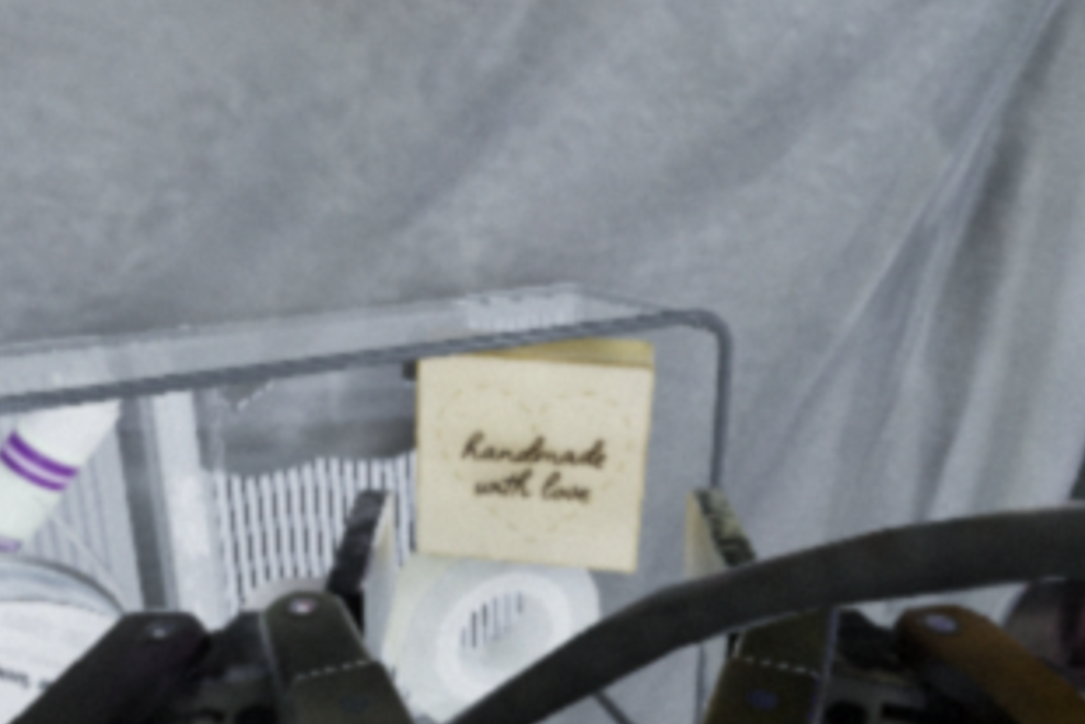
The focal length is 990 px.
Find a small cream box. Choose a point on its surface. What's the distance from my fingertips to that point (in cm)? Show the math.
Where the fingertips would meet: at (540, 531), depth ≈ 19.0 cm
Small cream box: at (540, 494), depth ≈ 22.2 cm
Ahead = object depth − fingertip depth = 22.2 − 19.0 = 3.2 cm
Right of the fingertips ≈ 0.1 cm
Down from the fingertips ≈ -0.4 cm
Distance = √(ahead² + right² + down²) = √(3.2² + 0.1² + (-0.4)²) = 3.2 cm
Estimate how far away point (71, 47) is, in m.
0.191
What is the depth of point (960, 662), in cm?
12.6
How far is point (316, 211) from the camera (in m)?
0.214
